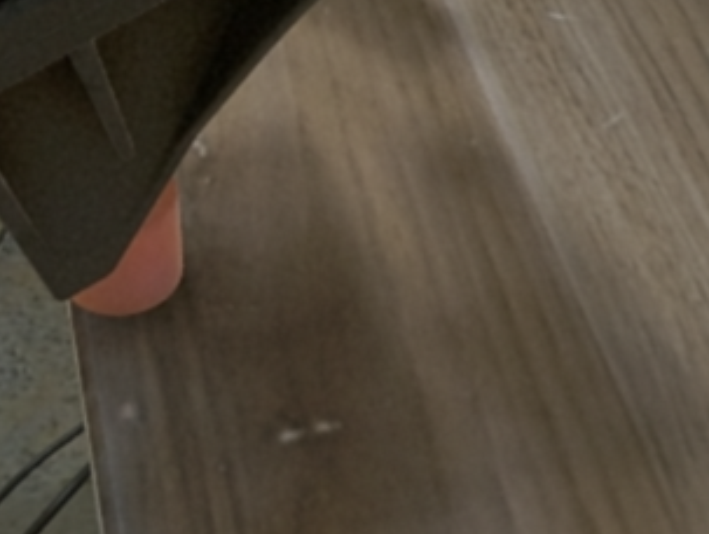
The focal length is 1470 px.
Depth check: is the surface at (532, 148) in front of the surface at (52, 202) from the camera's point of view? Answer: no
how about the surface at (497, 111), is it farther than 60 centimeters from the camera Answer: no
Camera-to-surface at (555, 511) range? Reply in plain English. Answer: It's 28.6 centimeters away.
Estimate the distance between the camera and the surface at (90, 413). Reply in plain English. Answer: Roughly 29.5 centimeters.
